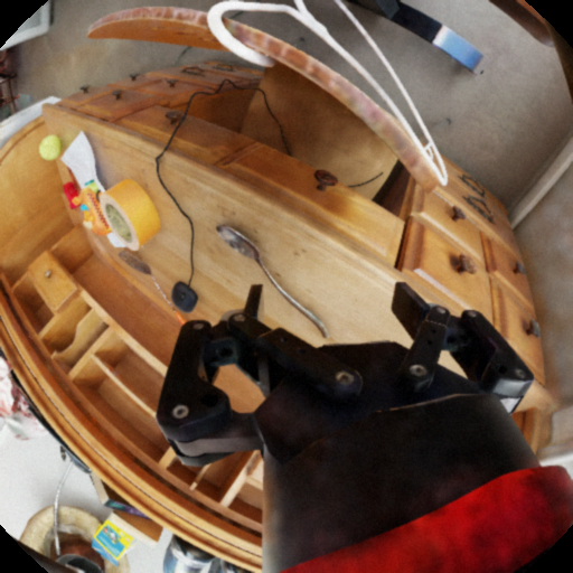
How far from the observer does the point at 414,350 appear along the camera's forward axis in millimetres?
83

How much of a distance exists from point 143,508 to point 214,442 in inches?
17.88

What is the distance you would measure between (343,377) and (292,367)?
1.7 cm

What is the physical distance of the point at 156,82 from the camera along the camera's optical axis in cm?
48.4

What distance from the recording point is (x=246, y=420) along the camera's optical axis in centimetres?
7.3

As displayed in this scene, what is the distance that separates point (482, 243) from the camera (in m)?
0.403

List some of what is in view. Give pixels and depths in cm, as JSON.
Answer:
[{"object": "metal spoon", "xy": [229, 236], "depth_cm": 30.4}, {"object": "small desk drawer", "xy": [55, 285], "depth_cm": 45.8}, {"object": "tape roll", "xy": [132, 216], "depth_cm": 32.5}, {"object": "white coat hanger", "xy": [228, 40], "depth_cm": 8.5}]

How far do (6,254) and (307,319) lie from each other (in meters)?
0.870

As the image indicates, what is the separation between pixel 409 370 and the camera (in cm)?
7.4

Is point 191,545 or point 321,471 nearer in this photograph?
point 321,471

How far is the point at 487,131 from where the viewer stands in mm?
520

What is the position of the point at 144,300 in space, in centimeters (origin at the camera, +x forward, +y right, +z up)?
(67.6, -41.7, -4.1)

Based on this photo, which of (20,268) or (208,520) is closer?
(208,520)

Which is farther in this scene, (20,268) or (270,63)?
(20,268)

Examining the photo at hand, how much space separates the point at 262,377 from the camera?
10.2 centimetres

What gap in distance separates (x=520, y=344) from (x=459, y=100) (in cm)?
71.8

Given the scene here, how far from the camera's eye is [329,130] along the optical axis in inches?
19.03

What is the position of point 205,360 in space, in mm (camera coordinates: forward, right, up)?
(110, -37, -34)
